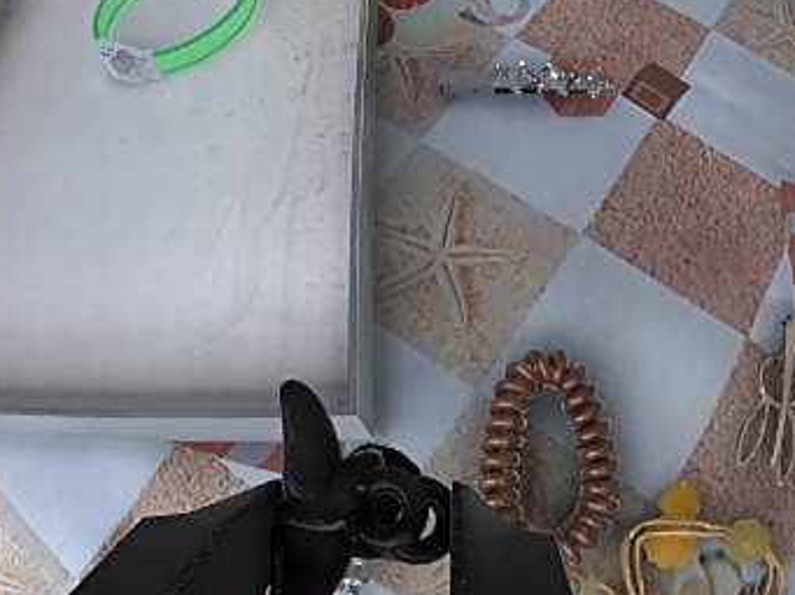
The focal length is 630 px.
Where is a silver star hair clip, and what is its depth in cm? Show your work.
Position in the image: (567, 82)
Opposite edges: (438, 75), (608, 83)
Span in pixels = sqrt((608 - 438)^2 + (83 - 75)^2) = 170 px
Physical span: about 6.5 cm
Distance from the camera = focal length * physical span / span in pixels = 630 * 6.5 / 170 = 24.1 cm
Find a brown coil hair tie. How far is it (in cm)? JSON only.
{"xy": [551, 372], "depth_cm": 18.1}
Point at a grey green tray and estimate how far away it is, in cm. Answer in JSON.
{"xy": [143, 208], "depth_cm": 21.1}
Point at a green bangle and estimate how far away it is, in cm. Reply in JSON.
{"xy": [120, 61], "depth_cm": 22.2}
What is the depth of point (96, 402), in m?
0.182
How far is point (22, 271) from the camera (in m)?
0.200
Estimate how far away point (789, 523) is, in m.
0.173
